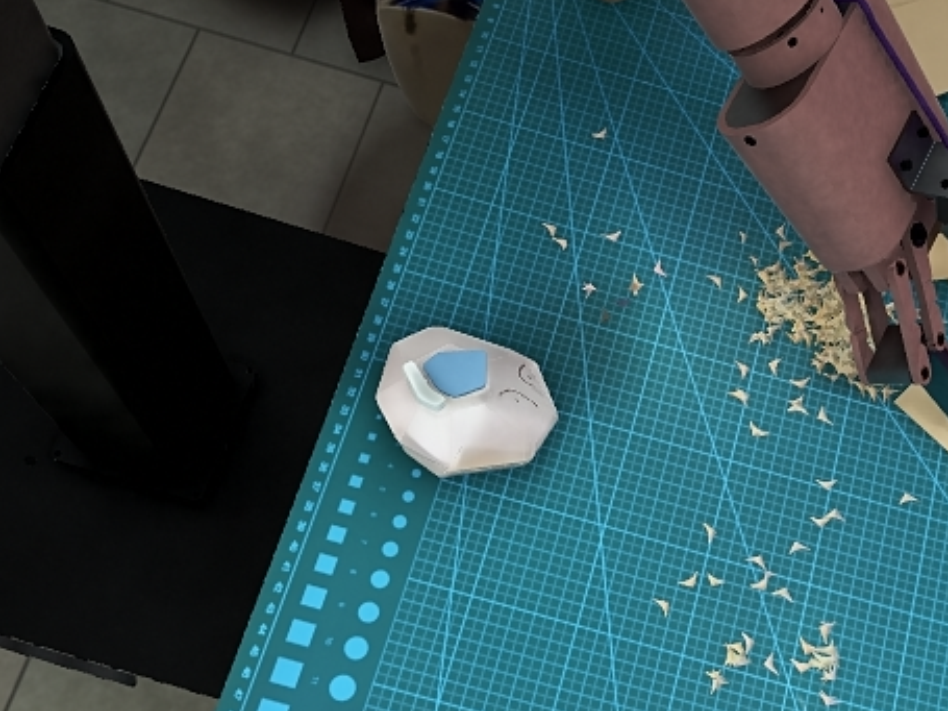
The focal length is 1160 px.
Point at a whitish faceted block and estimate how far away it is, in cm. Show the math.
Pixel: (490, 413)
Opposite edges: (380, 381), (547, 437)
Apparent size = √((547 - 380)² + (437 - 381)²) = 176 px
Real size ≈ 8.1 cm
Depth = focal length × real size / apparent size = 1160 × 8.1 / 176 = 53.4 cm
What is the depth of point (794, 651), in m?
0.55
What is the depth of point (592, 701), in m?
0.53
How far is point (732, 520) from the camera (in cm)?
56.3
